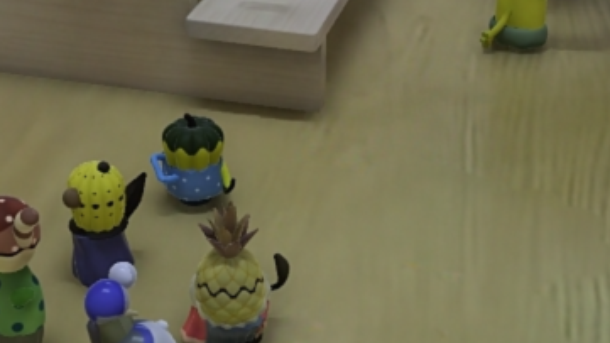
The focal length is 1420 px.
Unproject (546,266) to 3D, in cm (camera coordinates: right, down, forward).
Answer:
(10.1, 3.9, 59.0)

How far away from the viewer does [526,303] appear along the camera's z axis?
567 millimetres

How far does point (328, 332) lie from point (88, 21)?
0.816 ft

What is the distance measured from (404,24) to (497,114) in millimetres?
116

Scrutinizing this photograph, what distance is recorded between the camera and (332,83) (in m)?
0.737

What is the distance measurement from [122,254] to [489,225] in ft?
0.527

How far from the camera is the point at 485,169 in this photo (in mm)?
660

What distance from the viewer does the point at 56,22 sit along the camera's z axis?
2.374 feet

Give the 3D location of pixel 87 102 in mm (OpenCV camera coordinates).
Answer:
(-111, -35, 718)

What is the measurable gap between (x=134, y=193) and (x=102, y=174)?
2.4 cm

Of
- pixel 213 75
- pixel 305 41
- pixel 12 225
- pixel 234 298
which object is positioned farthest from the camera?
pixel 213 75

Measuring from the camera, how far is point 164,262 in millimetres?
591

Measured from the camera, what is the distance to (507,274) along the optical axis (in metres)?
0.585

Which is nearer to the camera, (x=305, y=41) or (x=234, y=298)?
(x=234, y=298)

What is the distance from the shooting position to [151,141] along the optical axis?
683mm

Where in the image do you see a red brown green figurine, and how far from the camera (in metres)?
[17,239], 0.490 metres

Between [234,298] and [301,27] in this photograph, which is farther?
[301,27]

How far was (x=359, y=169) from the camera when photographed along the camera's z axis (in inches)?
25.96
